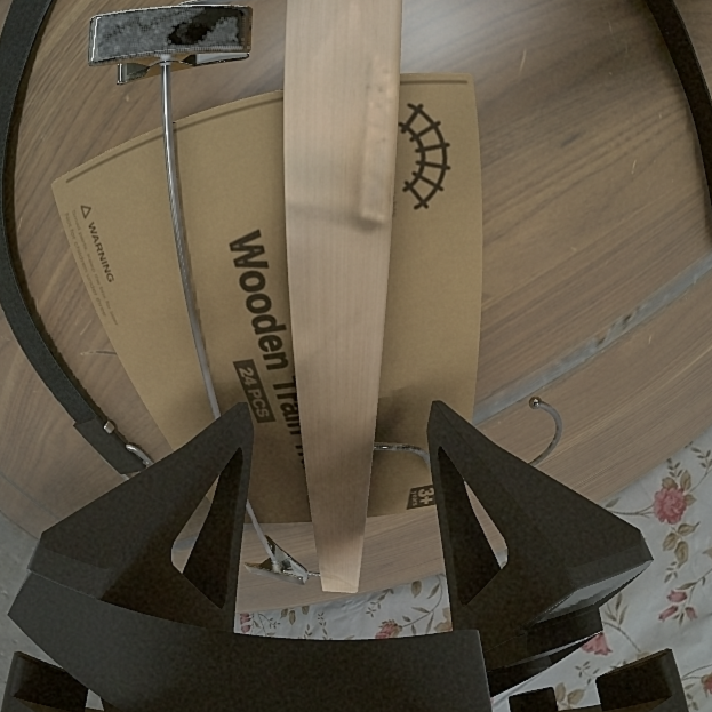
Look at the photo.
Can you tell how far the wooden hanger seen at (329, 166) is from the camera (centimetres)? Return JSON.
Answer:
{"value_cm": 7.8}
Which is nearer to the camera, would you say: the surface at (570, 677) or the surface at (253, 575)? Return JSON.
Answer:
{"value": "surface at (570, 677)"}
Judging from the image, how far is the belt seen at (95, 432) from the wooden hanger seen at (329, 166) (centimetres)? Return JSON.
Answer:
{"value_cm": 26.3}
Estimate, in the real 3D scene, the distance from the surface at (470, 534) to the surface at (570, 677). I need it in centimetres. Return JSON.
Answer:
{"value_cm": 38.0}
